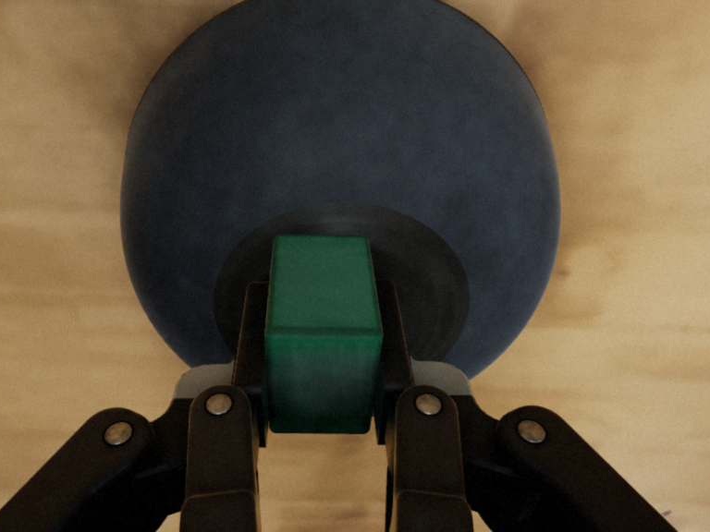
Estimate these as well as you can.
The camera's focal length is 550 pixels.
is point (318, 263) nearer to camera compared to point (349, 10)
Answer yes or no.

yes

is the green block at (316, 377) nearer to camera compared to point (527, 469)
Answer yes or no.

no

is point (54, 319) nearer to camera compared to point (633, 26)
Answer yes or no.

no

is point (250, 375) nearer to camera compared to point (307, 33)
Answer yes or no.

yes

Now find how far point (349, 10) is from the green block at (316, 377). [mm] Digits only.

105

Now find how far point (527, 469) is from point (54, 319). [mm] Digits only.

231

